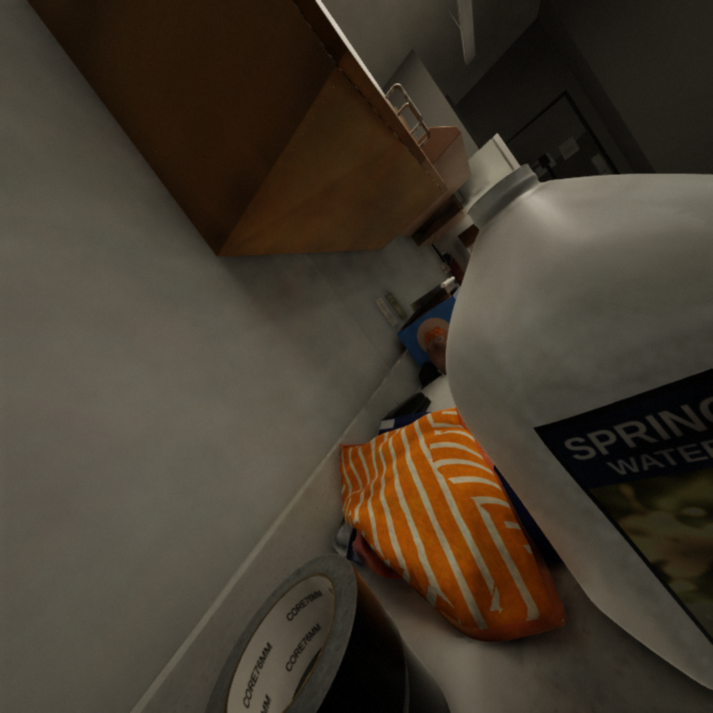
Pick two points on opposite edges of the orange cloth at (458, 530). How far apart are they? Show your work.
Actual size ≈ 12.1 cm
Edge pixels: (390, 568), (511, 502)
Apparent size = √((511 − 390)² + (568 − 502)²) = 138 px
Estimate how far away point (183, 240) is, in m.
0.457
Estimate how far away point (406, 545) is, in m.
0.244
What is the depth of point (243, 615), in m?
0.269
